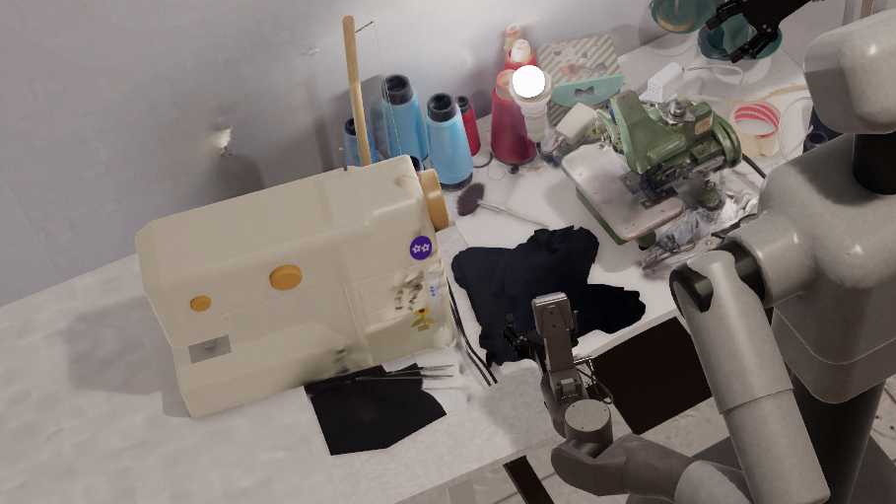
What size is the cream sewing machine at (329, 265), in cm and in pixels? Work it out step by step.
Physical size ≈ 39.6 cm
Endpoints: (155, 313), (435, 236)
Size in the image = √((435 - 155)² + (313 - 236)²) = 290 px
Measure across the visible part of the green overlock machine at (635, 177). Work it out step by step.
Physical size ≈ 25.1 cm
Endpoints: (592, 215), (713, 112)
Size in the image = √((713 - 592)² + (215 - 112)²) = 159 px
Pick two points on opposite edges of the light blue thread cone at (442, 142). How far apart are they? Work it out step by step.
Physical size ≈ 6.6 cm
Endpoints: (427, 146), (467, 136)
Size in the image = √((467 - 427)² + (146 - 136)²) = 41 px
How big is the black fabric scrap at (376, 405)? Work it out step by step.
Physical size ≈ 16.9 cm
Endpoints: (324, 435), (424, 379)
Size in the image = √((424 - 324)² + (435 - 379)²) = 115 px
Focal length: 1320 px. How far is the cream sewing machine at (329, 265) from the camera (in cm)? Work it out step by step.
Distance = focal length · physical size / size in the image = 1320 · 39.6 / 290 = 180.2 cm
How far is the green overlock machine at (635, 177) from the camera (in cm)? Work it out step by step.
Distance = focal length · physical size / size in the image = 1320 · 25.1 / 159 = 208.4 cm
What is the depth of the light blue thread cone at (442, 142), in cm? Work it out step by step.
Distance = focal length · physical size / size in the image = 1320 · 6.6 / 41 = 212.5 cm
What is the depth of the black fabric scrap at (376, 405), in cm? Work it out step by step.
Distance = focal length · physical size / size in the image = 1320 · 16.9 / 115 = 194.0 cm
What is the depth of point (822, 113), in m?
1.490
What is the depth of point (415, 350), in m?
2.011
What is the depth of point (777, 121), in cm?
223.3
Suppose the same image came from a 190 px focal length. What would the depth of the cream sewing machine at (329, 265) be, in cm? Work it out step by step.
Distance = focal length · physical size / size in the image = 190 · 39.6 / 290 = 25.9 cm
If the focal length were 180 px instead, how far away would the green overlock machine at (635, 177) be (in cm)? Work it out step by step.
Distance = focal length · physical size / size in the image = 180 · 25.1 / 159 = 28.4 cm
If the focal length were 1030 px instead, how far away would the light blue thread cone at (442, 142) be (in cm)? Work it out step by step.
Distance = focal length · physical size / size in the image = 1030 · 6.6 / 41 = 165.8 cm
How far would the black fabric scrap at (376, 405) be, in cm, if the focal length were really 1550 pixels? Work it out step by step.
Distance = focal length · physical size / size in the image = 1550 · 16.9 / 115 = 227.8 cm
